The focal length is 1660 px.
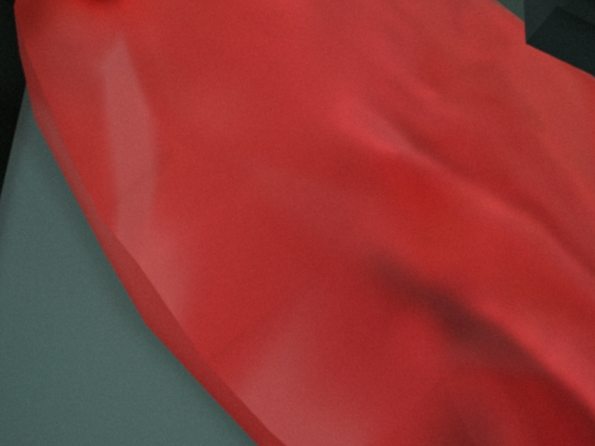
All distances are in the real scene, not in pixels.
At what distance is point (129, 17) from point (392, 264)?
130mm

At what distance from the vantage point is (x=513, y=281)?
593 mm

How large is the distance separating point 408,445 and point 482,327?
0.050 meters

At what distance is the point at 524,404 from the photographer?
0.580m

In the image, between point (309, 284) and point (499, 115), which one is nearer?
point (309, 284)

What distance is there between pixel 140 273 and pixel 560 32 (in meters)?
0.201

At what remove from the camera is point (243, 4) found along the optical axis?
62.9cm

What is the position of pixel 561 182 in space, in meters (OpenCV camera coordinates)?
(0.100, -0.015, 0.630)

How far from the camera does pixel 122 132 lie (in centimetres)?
59.5

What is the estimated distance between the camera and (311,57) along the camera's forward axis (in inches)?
24.61

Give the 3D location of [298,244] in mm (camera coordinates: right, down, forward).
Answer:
(1, 8, 590)

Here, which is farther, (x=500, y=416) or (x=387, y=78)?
(x=387, y=78)

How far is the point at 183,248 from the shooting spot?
0.584 meters

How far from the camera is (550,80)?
26.32 inches

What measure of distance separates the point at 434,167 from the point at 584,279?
68mm

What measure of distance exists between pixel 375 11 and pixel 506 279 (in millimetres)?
129

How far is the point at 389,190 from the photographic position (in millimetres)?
604

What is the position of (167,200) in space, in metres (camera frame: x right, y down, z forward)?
(-0.046, -0.008, 0.588)

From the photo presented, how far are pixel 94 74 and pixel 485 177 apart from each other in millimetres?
148

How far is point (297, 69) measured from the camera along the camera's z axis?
24.32 inches
